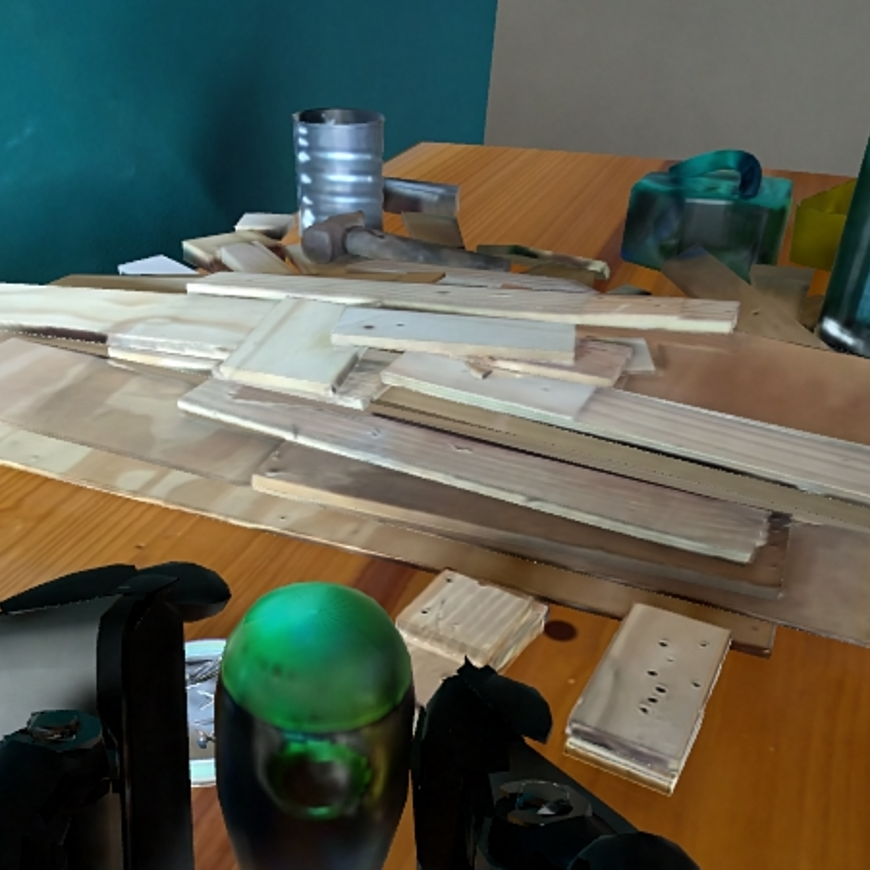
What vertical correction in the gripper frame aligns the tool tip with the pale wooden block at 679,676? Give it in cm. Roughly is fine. Move the gripper 12 centimeters down.
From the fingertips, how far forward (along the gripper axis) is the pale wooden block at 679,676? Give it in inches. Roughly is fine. Roughly 12 inches.
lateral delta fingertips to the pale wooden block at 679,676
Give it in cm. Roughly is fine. Approximately 17 centimeters right.
